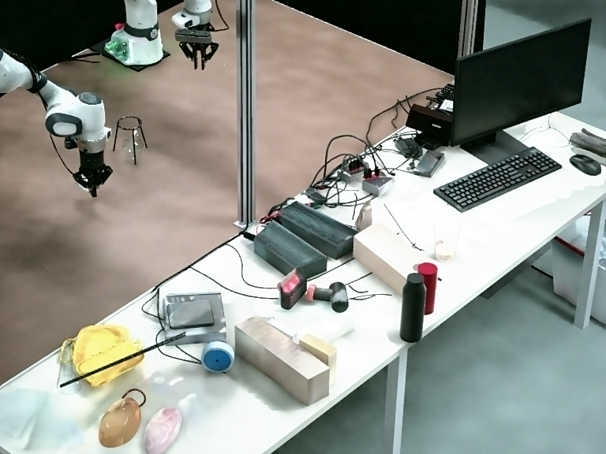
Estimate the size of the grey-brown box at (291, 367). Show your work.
True size ≈ 33.1 cm
Endpoints: (235, 324), (328, 395)
Apparent size = √((328 − 235)² + (395 − 324)²) = 117 px
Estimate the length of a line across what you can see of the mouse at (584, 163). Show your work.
True size ≈ 12.1 cm
Endpoints: (571, 156), (601, 173)
Apparent size = √((601 − 571)² + (173 − 156)²) = 34 px
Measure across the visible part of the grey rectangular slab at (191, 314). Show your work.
True size ≈ 12.6 cm
Endpoints: (168, 317), (212, 312)
Apparent size = √((212 − 168)² + (317 − 312)²) = 44 px
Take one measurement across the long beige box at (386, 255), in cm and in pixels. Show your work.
True size ≈ 13.8 cm
Endpoints: (373, 273), (401, 238)
Apparent size = √((401 − 373)² + (273 − 238)²) = 45 px
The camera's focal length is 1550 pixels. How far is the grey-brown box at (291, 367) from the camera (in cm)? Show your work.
Distance from the camera = focal length × true size ÷ apparent size = 1550 × 33.1 ÷ 117 = 438.5 cm
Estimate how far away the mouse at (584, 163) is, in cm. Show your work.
Distance from the camera = focal length × true size ÷ apparent size = 1550 × 12.1 ÷ 34 = 551.6 cm
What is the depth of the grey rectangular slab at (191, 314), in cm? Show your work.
Distance from the camera = focal length × true size ÷ apparent size = 1550 × 12.6 ÷ 44 = 443.9 cm
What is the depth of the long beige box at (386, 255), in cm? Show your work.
Distance from the camera = focal length × true size ÷ apparent size = 1550 × 13.8 ÷ 45 = 475.3 cm
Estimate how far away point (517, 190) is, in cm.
505.1
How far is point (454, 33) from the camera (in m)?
5.632
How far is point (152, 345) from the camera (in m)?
4.271
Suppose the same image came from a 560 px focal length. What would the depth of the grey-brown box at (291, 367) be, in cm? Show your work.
Distance from the camera = focal length × true size ÷ apparent size = 560 × 33.1 ÷ 117 = 158.4 cm
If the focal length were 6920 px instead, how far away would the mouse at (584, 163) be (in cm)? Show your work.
Distance from the camera = focal length × true size ÷ apparent size = 6920 × 12.1 ÷ 34 = 2462.7 cm
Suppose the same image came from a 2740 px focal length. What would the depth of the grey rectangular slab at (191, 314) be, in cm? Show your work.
Distance from the camera = focal length × true size ÷ apparent size = 2740 × 12.6 ÷ 44 = 784.6 cm
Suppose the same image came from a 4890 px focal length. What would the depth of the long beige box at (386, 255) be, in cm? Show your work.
Distance from the camera = focal length × true size ÷ apparent size = 4890 × 13.8 ÷ 45 = 1499.6 cm
